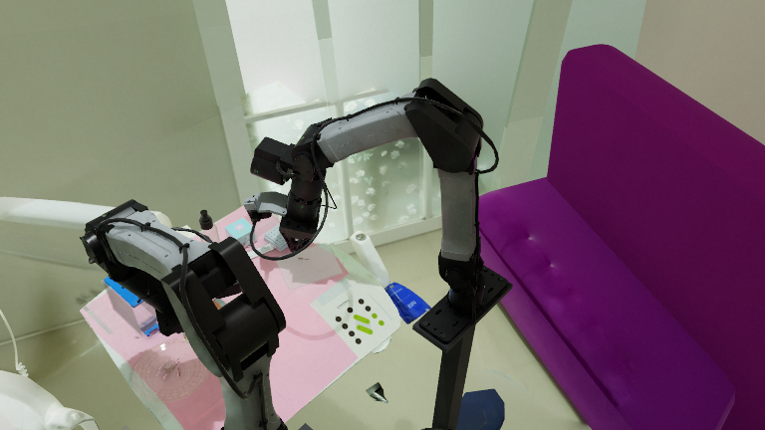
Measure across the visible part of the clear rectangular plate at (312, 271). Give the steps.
True size ≈ 11.1 cm
Opposite edges: (281, 274), (334, 257)
Size in the image = sqrt((334 - 281)^2 + (274 - 257)^2) = 56 px
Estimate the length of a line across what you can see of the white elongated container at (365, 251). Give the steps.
True size ≈ 12.7 cm
Opposite edges: (355, 232), (384, 285)
Size in the image = sqrt((384 - 355)^2 + (285 - 232)^2) = 60 px
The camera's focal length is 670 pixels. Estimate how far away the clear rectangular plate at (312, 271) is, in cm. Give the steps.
Depth = focal length * true size / size in the image = 670 * 11.1 / 56 = 132.8 cm
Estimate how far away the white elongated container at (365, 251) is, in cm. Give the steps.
Depth = focal length * true size / size in the image = 670 * 12.7 / 60 = 141.8 cm
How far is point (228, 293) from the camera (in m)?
0.986
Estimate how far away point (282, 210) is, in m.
1.212
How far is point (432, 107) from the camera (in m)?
0.975
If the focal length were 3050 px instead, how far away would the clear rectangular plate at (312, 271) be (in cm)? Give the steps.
Depth = focal length * true size / size in the image = 3050 * 11.1 / 56 = 604.6 cm
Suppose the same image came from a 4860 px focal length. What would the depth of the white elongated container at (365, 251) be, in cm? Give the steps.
Depth = focal length * true size / size in the image = 4860 * 12.7 / 60 = 1028.7 cm
